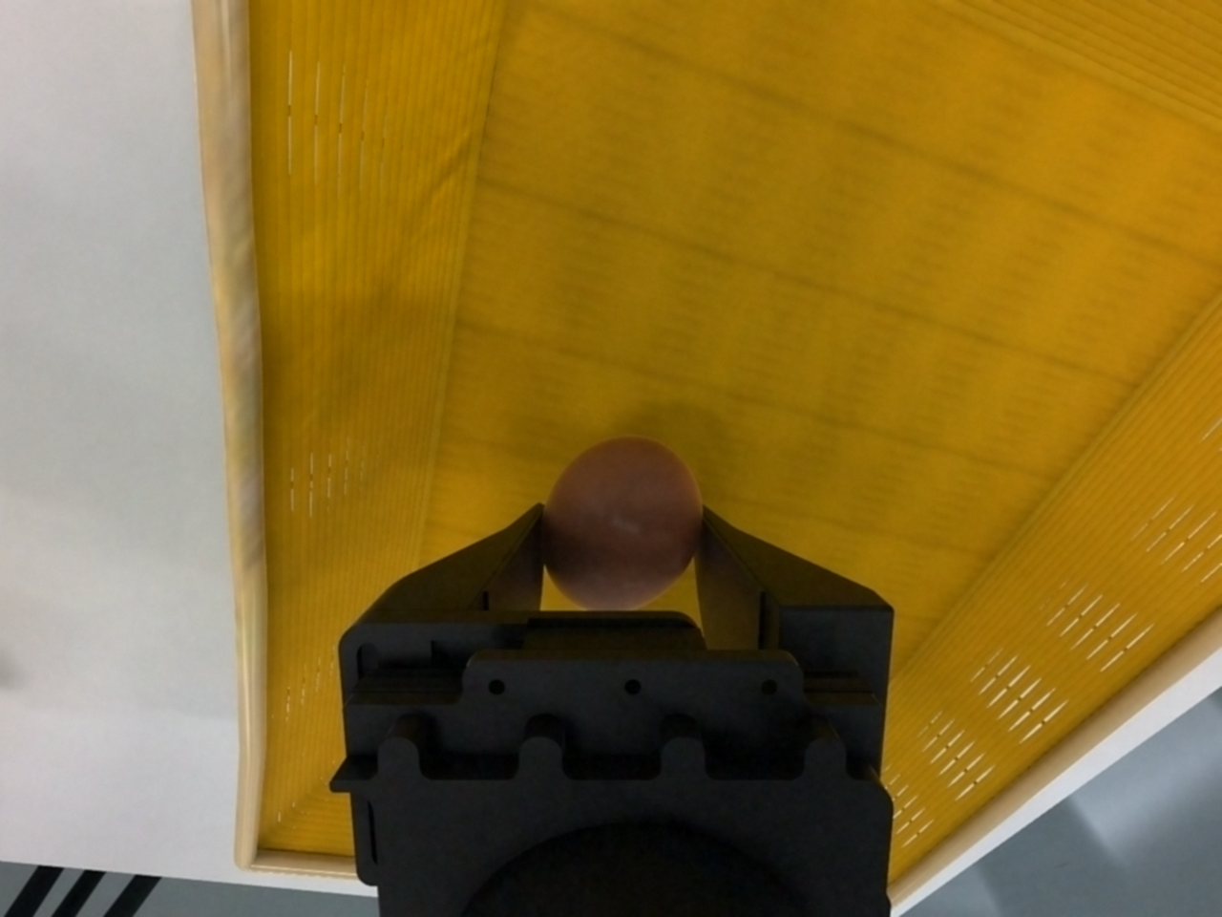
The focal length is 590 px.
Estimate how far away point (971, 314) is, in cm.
20.3
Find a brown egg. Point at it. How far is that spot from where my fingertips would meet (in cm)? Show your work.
Where the fingertips would meet: pixel (621, 522), depth ≈ 18.2 cm
Brown egg: pixel (626, 541), depth ≈ 15.0 cm
Ahead = object depth - fingertip depth = 15.0 - 18.2 = -3.2 cm
Right of the fingertips ≈ 0.1 cm
Down from the fingertips ≈ 0.1 cm
Distance = √(ahead² + right² + down²) = √((-3.2)² + 0.1² + 0.1²) = 3.2 cm
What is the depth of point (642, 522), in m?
0.149
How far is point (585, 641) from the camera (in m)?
0.095
